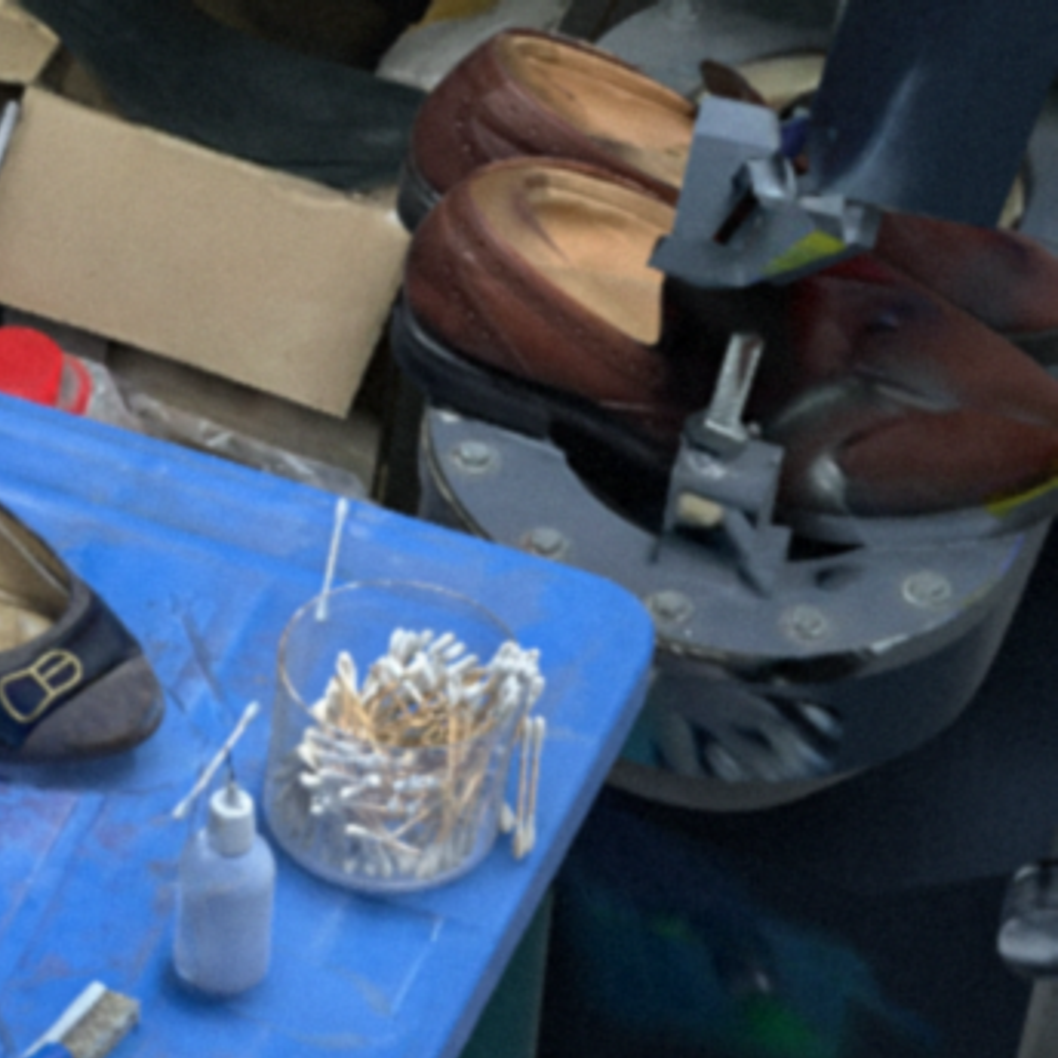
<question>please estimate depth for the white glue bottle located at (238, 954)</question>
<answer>3.15 metres</answer>
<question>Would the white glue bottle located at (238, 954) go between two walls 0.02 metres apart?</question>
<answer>Nope</answer>
